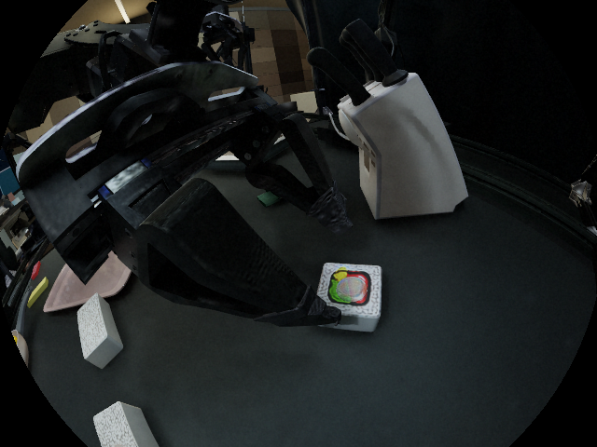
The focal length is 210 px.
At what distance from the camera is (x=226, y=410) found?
0.269ft

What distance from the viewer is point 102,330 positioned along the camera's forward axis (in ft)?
0.335

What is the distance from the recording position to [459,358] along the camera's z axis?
0.266ft

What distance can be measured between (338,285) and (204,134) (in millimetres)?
105

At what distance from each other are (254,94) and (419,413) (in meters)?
0.215

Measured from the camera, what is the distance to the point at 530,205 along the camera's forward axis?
15.5 cm

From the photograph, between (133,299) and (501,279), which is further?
(133,299)

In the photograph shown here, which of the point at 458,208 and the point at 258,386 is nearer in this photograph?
the point at 258,386

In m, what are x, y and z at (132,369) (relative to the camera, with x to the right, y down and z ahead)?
(-0.125, 0.111, 0.098)

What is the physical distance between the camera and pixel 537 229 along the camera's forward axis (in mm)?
132

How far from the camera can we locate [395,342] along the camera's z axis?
10.3 centimetres

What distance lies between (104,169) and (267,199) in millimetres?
209

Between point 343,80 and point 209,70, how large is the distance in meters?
0.095

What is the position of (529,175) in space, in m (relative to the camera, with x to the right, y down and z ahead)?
(0.435, -0.091, 0.219)

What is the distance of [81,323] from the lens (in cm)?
10.4

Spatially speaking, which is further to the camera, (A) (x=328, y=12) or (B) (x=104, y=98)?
(A) (x=328, y=12)

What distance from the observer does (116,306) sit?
14.7cm
